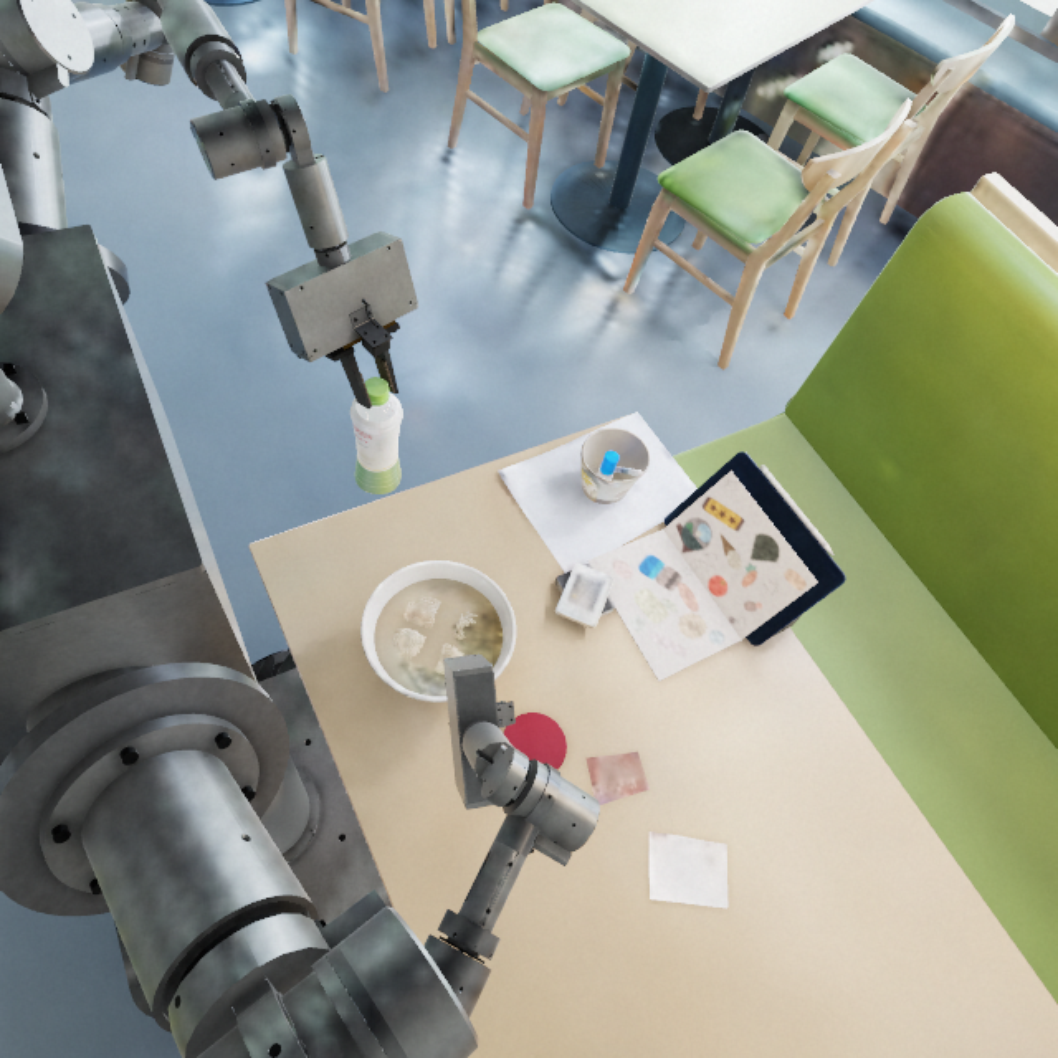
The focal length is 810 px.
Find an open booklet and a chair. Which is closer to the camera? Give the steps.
Open booklet: at (698, 599), depth ≈ 128.4 cm
Chair: at (748, 187), depth ≈ 232.7 cm
Depths: 128.4 < 232.7
Closer: open booklet
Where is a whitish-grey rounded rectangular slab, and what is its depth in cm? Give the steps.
Position in the image: (586, 592)
Edge pixels: (565, 587), (604, 603)
Apparent size = √((604 - 565)² + (603 - 587)²) = 42 px
Real size ≈ 6.5 cm
Distance from the camera = focal length · real size / apparent size = 810 · 6.5 / 42 = 125.4 cm
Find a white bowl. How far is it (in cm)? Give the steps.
Position in the image: (387, 599)
Edge pixels: (367, 660), (507, 597)
Apparent size = √((507 - 367)² + (660 - 597)²) = 154 px
Real size ≈ 21.0 cm
Distance from the camera = focal length · real size / apparent size = 810 · 21.0 / 154 = 110.5 cm
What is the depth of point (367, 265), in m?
0.873
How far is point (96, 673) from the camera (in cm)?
49.3
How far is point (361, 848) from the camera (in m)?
1.444
